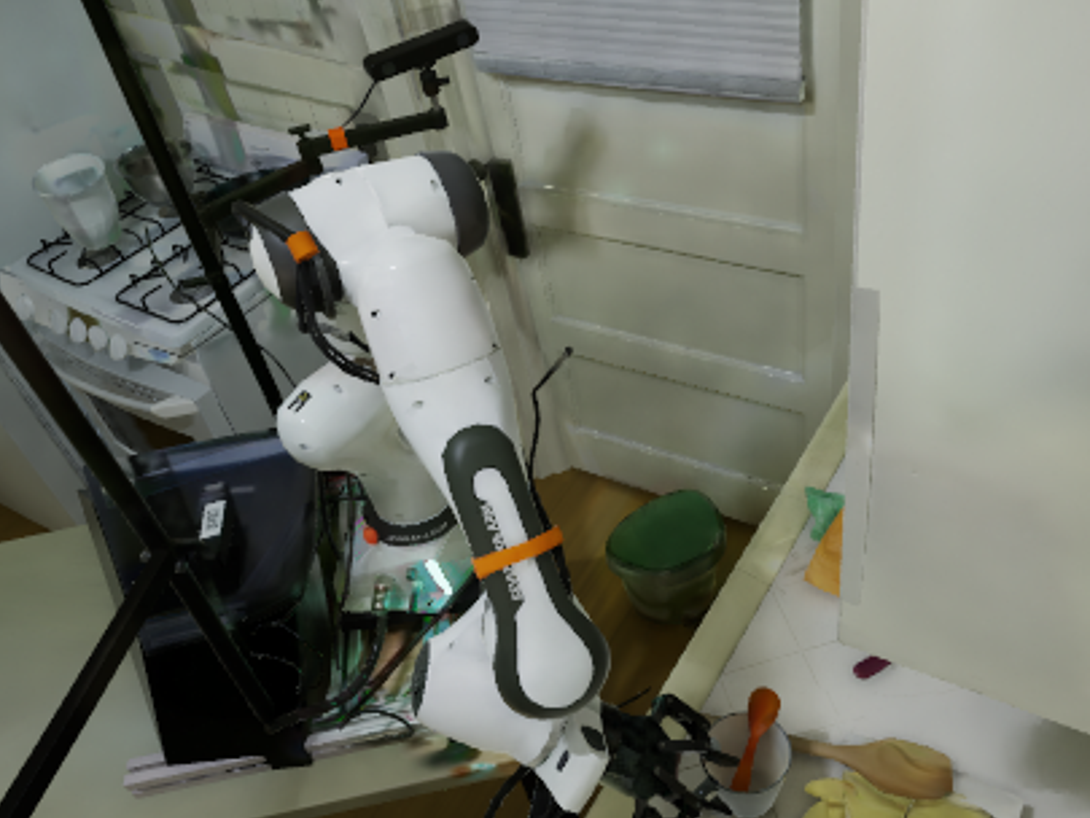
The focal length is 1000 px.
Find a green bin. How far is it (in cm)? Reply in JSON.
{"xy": [671, 547], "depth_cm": 230.9}
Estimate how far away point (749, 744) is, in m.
1.104
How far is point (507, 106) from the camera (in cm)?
207.5
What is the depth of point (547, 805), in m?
1.003
